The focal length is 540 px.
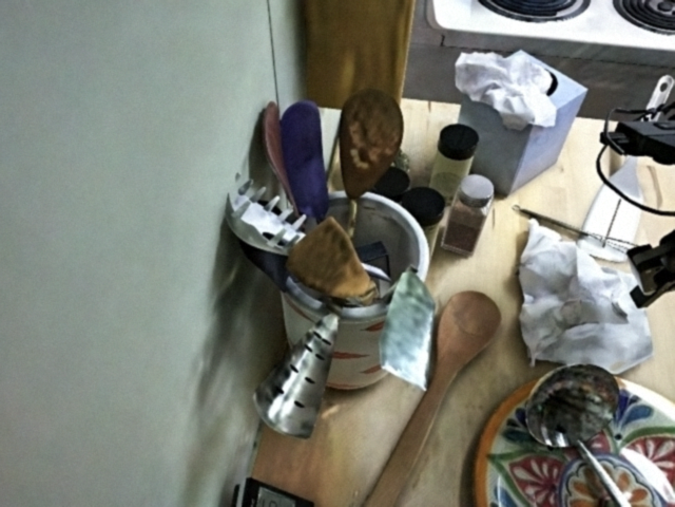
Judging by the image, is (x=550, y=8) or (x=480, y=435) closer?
(x=480, y=435)

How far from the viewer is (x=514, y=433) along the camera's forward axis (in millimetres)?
547

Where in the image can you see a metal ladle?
(550,417)

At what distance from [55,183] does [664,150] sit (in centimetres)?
50.2

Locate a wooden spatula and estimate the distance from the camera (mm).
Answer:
(345, 277), 403 mm

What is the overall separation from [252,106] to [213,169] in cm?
8.2

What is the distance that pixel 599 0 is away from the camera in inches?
41.65

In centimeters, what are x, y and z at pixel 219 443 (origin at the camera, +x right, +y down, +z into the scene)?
(-9.3, 15.0, 42.5)

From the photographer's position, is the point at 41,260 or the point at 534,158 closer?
the point at 41,260

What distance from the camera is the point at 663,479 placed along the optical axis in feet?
1.742

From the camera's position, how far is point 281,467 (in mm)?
543

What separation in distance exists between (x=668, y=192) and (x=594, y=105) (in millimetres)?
377

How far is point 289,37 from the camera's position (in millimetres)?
457

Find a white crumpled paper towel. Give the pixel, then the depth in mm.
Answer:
(553, 278), 640 mm

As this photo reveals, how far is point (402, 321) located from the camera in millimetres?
383

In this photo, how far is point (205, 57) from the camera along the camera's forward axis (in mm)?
282

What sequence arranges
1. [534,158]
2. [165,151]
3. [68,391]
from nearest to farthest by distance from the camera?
[68,391], [165,151], [534,158]

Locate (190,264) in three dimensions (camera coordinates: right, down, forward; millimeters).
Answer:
(-84, 6, 305)

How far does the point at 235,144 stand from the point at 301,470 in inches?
13.67

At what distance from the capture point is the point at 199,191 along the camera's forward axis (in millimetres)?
303

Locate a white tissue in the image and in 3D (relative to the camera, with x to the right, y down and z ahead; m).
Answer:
(522, 107), at (0.226, -0.178, 0.653)

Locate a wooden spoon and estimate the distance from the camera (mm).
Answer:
[462, 330], 626 mm
